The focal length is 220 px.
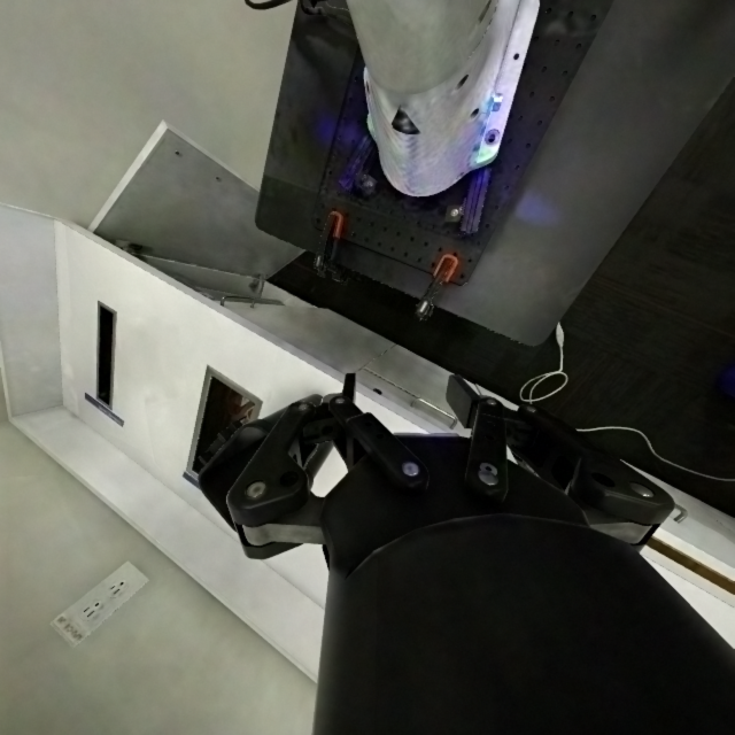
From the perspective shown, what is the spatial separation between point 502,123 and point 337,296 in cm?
106.0

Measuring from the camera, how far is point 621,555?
36mm

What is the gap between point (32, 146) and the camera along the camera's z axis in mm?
505

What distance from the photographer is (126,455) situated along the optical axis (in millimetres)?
704

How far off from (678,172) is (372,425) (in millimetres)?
1505

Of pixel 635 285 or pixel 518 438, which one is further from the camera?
pixel 635 285

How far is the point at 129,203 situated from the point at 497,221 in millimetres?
874

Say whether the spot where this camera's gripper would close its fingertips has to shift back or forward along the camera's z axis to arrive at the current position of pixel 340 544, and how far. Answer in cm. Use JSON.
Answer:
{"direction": "back", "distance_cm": 11.4}

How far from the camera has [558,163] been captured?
307mm

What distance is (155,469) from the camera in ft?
2.208

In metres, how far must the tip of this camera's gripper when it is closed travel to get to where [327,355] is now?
0.439

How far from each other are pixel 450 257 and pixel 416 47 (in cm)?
22.3

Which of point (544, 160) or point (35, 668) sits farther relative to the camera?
point (35, 668)

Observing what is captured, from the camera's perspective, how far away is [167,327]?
1.731 feet

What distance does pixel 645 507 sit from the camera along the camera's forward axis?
68 millimetres

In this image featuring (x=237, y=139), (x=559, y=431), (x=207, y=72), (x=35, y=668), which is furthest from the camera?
(x=237, y=139)

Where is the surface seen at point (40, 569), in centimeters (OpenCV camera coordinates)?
(-69.5, 42.9, 47.2)

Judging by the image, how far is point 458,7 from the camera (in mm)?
141

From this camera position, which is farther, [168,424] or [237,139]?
[237,139]

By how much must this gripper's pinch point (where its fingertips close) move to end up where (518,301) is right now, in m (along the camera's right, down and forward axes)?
(0.216, -0.115, 0.182)

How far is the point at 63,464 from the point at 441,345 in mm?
1413

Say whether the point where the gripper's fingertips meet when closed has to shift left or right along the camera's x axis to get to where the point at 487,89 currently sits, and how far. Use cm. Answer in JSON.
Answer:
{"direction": "right", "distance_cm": 9.0}

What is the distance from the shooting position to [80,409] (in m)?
0.727

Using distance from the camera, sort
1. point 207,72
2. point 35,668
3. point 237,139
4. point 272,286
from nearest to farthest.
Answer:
point 35,668 < point 207,72 < point 237,139 < point 272,286

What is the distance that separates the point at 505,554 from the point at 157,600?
84.0 centimetres

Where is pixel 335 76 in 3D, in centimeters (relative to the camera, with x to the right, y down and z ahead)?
(-5.2, -47.8, 36.4)

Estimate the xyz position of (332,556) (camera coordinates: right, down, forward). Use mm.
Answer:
(-9, 50, 58)
